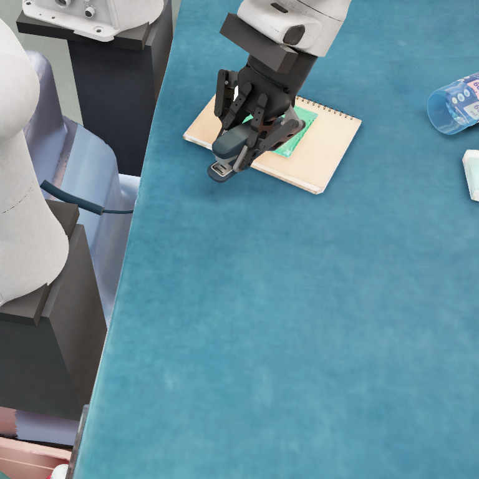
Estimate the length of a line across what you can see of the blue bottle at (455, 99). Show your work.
Real span ≈ 6.6 cm
Opposite edges: (449, 84), (468, 126)
Span in pixels = √((468 - 449)² + (126 - 84)²) = 46 px
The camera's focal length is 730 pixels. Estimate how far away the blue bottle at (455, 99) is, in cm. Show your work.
Distance from the camera = focal length × real span / span in pixels = 730 × 6.6 / 46 = 104.7 cm
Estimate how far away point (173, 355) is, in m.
0.84
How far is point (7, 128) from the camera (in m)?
0.59
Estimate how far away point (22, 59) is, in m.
0.58
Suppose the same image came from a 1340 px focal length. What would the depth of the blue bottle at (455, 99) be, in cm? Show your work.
Distance from the camera = focal length × real span / span in pixels = 1340 × 6.6 / 46 = 192.3 cm
